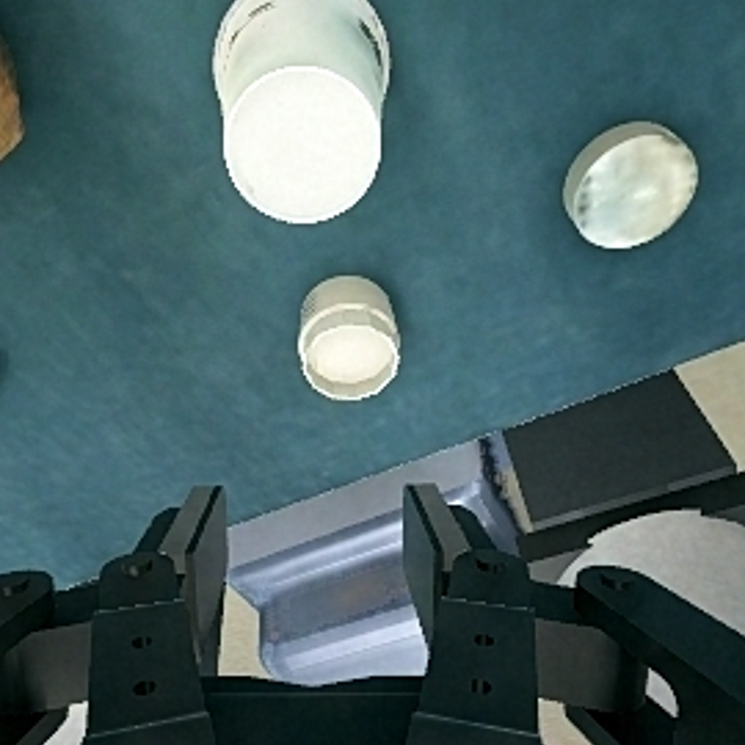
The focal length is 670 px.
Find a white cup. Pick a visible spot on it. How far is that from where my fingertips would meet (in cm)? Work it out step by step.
Where the fingertips would meet: at (314, 534), depth ≈ 15.2 cm
White cup: at (282, 144), depth ≈ 22.5 cm
Ahead = object depth − fingertip depth = 22.5 − 15.2 = 7.3 cm
Right of the fingertips ≈ -1.0 cm
Down from the fingertips ≈ -11.6 cm
Total distance = √(ahead² + right² + down²) = √(7.3² + (-1.0)² + (-11.6)²) = 13.7 cm
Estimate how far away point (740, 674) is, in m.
0.082
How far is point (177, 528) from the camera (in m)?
0.129
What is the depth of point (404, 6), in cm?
27.0
